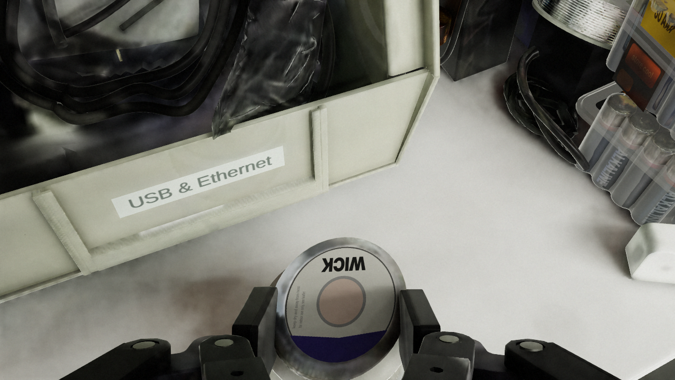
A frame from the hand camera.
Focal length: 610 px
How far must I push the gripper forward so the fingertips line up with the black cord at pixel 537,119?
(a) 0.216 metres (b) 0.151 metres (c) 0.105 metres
b
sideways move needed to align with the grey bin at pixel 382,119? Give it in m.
Right 0.019 metres
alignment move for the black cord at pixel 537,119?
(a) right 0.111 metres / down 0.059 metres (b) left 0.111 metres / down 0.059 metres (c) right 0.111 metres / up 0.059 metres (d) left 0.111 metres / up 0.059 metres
c
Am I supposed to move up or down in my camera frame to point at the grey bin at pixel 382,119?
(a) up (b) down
a
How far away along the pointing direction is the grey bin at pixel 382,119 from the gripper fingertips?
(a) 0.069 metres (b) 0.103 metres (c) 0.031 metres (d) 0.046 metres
a
